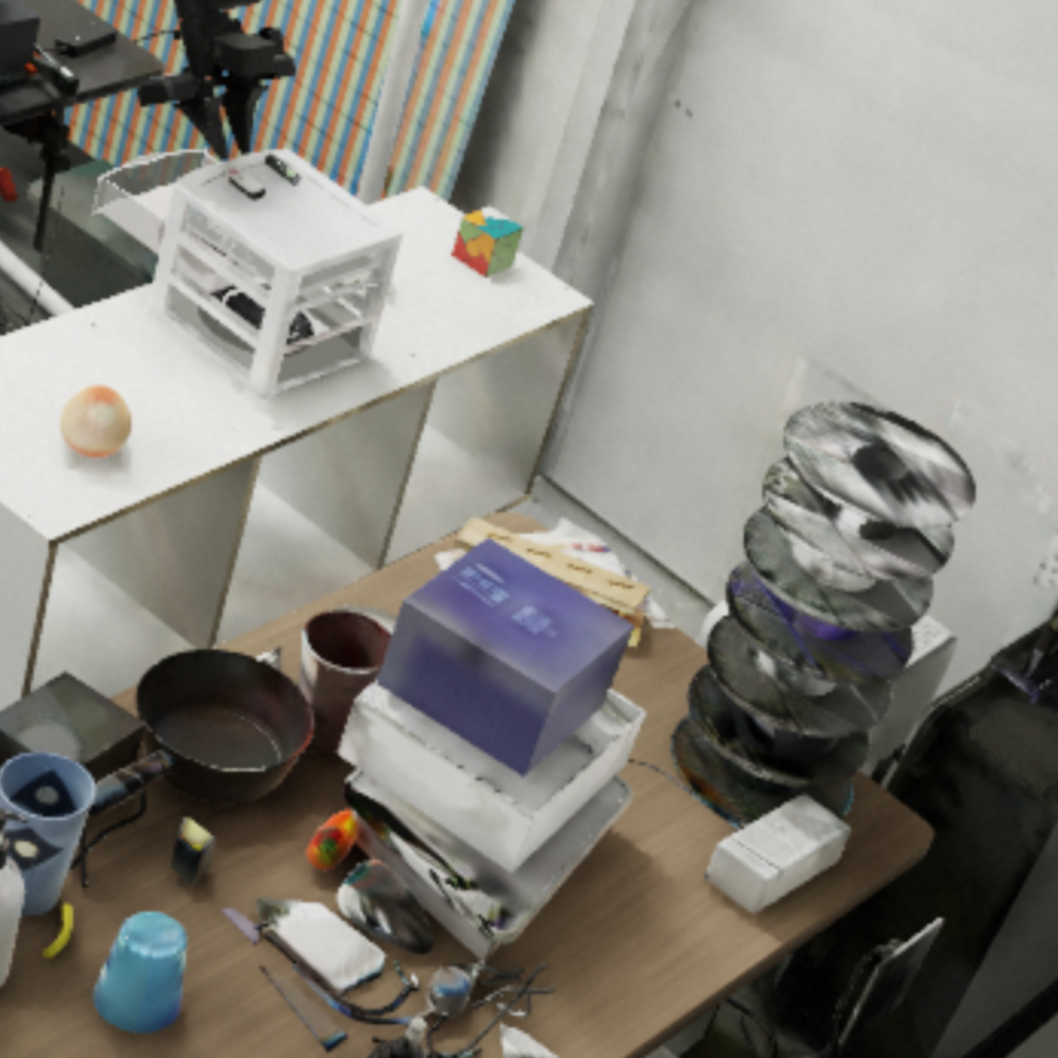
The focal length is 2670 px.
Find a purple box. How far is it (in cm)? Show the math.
Pixel: (556, 654)
Edge pixels: (454, 734), (551, 573)
Span in pixels = √((551 − 454)² + (734 − 573)²) = 188 px
Actual span ≈ 18.7 cm
Distance = focal length × actual span / span in pixels = 2670 × 18.7 / 188 = 265.6 cm
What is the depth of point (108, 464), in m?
2.812
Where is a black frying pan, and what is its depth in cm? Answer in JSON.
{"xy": [221, 736], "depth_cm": 265.0}
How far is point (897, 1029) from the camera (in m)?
3.504
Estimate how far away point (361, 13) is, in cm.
404.6
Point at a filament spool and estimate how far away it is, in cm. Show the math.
Pixel: (791, 565)
Edge pixels: (744, 542), (923, 615)
Span in pixels = √((923 − 744)² + (615 − 542)²) = 193 px
Actual span ≈ 19.4 cm
Distance = focal length × actual span / span in pixels = 2670 × 19.4 / 193 = 268.4 cm
